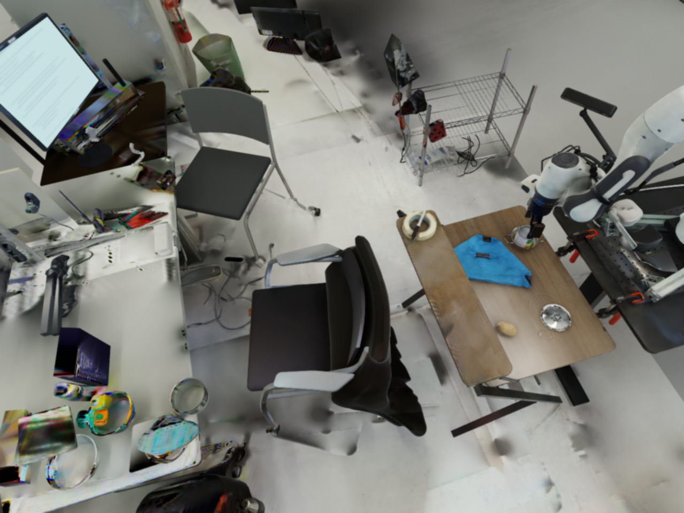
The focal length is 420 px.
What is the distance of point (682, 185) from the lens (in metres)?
1.565

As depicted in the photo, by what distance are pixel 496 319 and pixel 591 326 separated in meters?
0.304

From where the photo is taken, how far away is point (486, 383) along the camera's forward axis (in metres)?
1.309

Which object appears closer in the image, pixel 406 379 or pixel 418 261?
pixel 418 261

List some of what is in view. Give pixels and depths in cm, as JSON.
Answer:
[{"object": "silver pot lid", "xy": [560, 319], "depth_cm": 139.3}, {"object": "blue cloth", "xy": [479, 252], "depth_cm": 155.7}]

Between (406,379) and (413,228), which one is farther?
(406,379)

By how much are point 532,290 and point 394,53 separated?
4.560ft

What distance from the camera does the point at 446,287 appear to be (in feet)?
4.439

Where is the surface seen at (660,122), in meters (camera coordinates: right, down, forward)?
(0.750, -0.315, 0.977)

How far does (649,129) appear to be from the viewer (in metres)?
1.003

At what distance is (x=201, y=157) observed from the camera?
228.5cm

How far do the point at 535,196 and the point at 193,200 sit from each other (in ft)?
5.226

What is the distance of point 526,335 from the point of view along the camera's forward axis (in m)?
1.378

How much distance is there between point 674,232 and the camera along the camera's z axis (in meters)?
1.395

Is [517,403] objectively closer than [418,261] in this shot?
No

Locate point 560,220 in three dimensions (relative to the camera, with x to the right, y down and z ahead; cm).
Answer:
(80.6, -13.3, 153.4)

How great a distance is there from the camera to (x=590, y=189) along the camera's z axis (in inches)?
44.90

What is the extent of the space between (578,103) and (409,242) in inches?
28.67
